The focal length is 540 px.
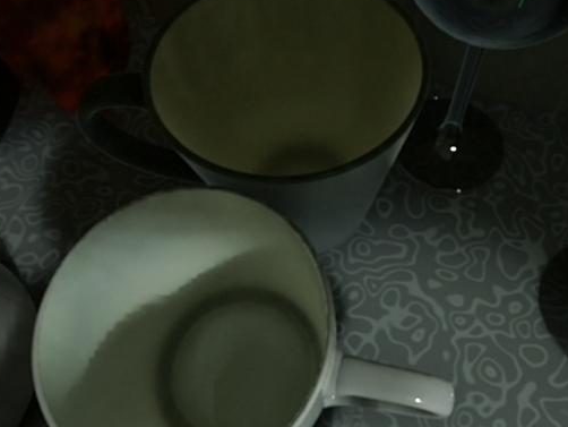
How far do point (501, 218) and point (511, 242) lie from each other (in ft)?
0.04

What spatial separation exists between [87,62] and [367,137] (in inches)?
5.59

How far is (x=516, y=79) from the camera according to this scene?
272mm

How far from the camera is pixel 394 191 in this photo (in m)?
0.27

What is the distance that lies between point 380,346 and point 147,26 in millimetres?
238

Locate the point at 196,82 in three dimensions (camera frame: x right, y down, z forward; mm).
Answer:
(-34, -53, 217)

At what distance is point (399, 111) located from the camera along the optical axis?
0.661 ft

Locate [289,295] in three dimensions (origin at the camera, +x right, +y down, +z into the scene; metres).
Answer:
(0.003, 0.035, 0.232)

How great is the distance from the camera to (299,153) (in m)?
0.28

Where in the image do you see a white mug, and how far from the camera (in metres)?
(143, 310), 0.213 metres

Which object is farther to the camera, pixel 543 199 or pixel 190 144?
pixel 543 199

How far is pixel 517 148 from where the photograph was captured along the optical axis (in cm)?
27.5

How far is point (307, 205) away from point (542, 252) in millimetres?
136

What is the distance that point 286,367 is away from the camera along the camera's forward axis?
22.8 centimetres

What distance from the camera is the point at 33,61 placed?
0.25m

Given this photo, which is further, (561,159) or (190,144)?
(561,159)

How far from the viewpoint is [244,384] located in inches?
8.91
